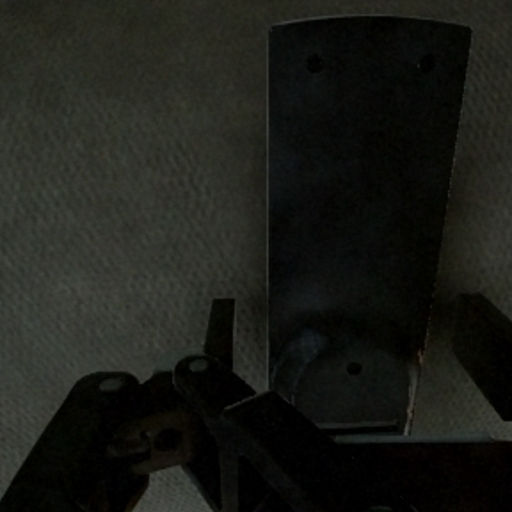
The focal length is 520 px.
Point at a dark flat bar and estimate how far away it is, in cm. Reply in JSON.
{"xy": [379, 79], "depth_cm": 12.5}
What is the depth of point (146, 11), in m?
0.174
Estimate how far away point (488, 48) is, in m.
0.165
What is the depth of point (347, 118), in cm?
12.9
